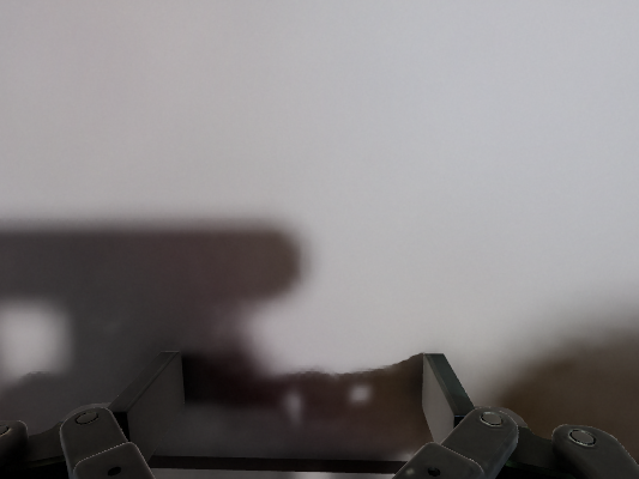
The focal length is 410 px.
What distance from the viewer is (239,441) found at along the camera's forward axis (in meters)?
0.157

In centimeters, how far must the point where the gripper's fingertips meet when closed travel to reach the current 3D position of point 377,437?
3.9

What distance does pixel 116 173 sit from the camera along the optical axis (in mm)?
137

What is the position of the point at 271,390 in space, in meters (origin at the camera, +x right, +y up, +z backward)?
(-0.017, -0.055, -0.151)

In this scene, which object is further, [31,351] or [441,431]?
[31,351]

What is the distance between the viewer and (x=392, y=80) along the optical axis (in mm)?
127

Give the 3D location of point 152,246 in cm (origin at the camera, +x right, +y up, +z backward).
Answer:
(-5.7, -0.2, -14.2)

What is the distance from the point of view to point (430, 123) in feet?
0.424

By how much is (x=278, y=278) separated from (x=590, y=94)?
0.374ft

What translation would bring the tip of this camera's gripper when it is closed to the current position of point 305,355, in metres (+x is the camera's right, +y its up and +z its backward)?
(0.000, 0.006, 0.014)

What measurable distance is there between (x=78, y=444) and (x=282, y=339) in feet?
0.222

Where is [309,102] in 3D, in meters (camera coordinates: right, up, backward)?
(-0.003, 0.043, -0.130)

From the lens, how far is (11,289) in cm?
14.8

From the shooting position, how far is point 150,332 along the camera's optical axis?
149mm

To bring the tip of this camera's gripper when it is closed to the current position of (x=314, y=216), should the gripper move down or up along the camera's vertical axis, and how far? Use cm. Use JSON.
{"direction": "up", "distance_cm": 5.5}

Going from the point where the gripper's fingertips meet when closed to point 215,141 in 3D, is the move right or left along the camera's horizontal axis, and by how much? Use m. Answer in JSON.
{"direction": "left", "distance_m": 0.028}

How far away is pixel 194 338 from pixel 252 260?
0.119 ft

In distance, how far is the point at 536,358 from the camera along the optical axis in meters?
0.144

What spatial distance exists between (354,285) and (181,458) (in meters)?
0.094

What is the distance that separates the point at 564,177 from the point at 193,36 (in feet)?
0.406

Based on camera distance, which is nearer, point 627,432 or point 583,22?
point 583,22

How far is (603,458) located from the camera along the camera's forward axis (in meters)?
0.086

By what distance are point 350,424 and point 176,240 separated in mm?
92

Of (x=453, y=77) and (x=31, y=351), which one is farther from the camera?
(x=31, y=351)

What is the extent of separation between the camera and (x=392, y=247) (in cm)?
13.8
